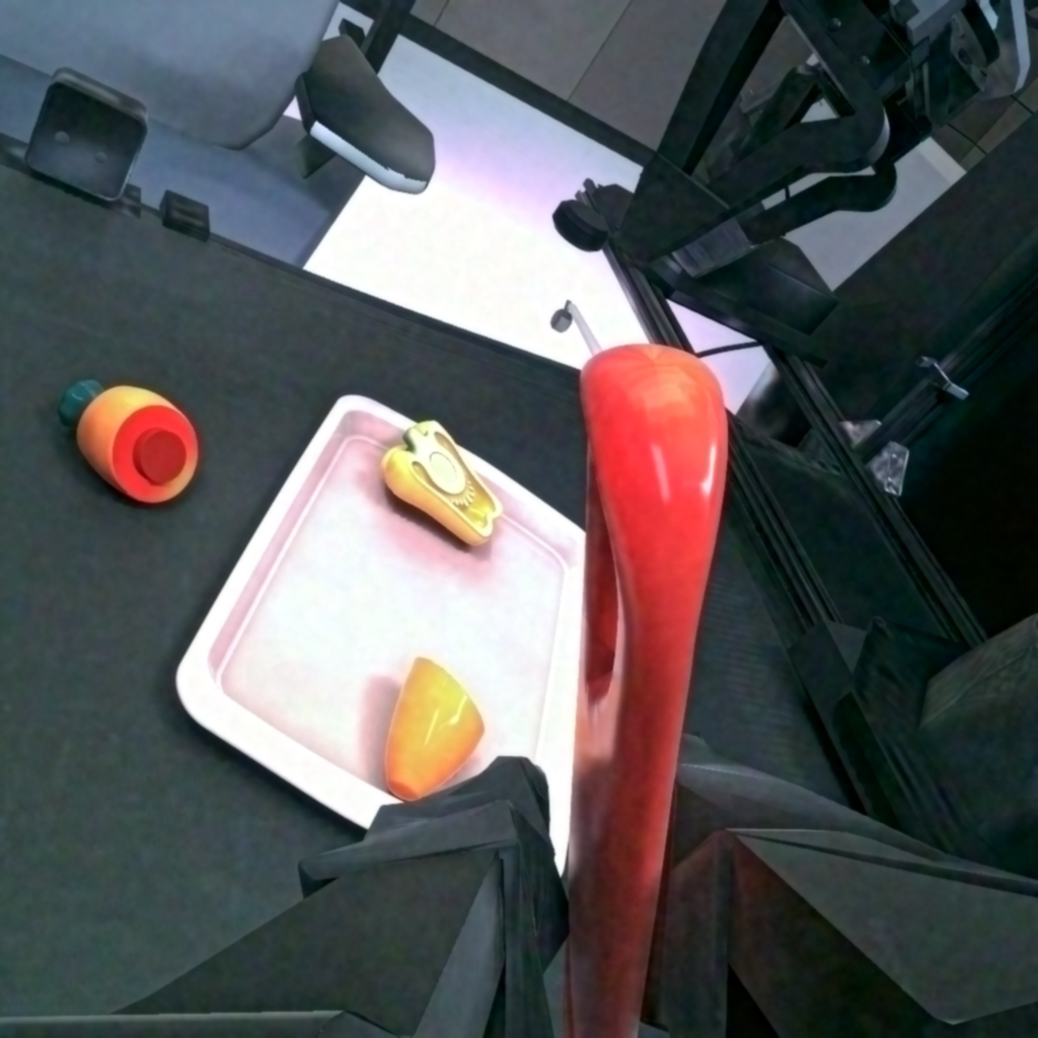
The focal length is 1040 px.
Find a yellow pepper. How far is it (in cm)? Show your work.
Location: (438, 466)
Endpoints: (403, 445), (492, 534)
Apparent size = √((492 - 403)² + (534 - 445)²) = 126 px
Real size ≈ 5.7 cm
Depth = focal length · real size / apparent size = 1040 · 5.7 / 126 = 47.0 cm
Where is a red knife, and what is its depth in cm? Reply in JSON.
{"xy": [653, 621], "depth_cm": 5.5}
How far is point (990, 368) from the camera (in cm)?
76.9
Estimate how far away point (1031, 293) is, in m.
0.722
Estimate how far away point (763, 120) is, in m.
0.362
